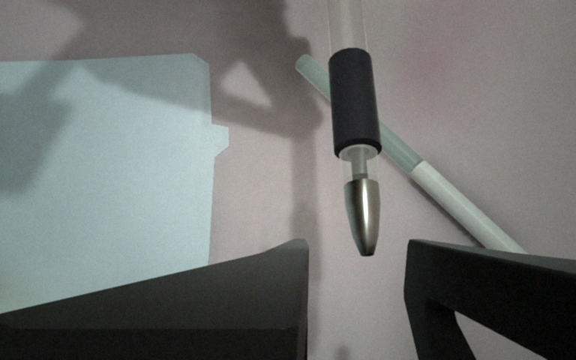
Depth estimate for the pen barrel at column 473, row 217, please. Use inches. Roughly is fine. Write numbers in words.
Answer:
seven inches
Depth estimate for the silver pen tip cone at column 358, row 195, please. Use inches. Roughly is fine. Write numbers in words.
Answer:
four inches
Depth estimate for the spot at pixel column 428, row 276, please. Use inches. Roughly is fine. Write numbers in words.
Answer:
three inches
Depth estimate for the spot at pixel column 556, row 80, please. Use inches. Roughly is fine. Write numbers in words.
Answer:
eight inches
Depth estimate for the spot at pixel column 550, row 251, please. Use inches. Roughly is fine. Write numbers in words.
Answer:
seven inches
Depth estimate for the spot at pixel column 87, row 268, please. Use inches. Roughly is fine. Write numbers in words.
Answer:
seven inches
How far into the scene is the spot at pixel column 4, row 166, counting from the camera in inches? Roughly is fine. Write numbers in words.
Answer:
seven inches
